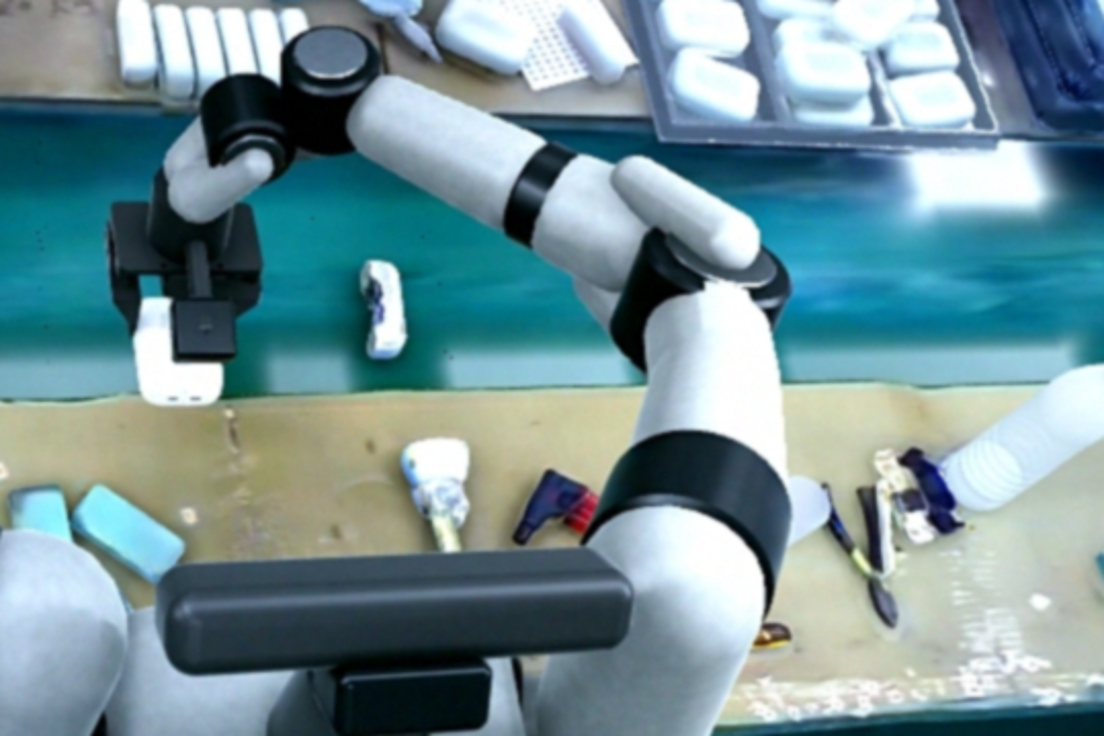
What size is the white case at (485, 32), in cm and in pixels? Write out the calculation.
True span ≈ 9.0 cm
Edges: (442, 13), (528, 52)
Apparent span = √((528 - 442)² + (52 - 13)²) = 94 px
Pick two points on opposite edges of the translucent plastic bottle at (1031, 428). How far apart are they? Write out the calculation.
True span ≈ 6.1 cm
Edges: (1017, 408), (1057, 467)
Apparent span = √((1057 - 1017)² + (467 - 408)²) = 71 px
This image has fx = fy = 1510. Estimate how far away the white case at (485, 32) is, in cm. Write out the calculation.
Depth = focal length × true span / apparent span = 1510 × 9.0 / 94 = 144.6 cm
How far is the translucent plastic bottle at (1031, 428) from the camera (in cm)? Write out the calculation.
Depth = focal length × true span / apparent span = 1510 × 6.1 / 71 = 129.7 cm
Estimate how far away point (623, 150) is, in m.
1.488
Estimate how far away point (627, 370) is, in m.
1.384
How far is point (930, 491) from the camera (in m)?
1.370
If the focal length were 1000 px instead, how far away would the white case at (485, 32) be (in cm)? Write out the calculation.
Depth = focal length × true span / apparent span = 1000 × 9.0 / 94 = 95.7 cm
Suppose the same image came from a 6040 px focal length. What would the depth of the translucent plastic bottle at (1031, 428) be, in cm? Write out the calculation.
Depth = focal length × true span / apparent span = 6040 × 6.1 / 71 = 518.9 cm
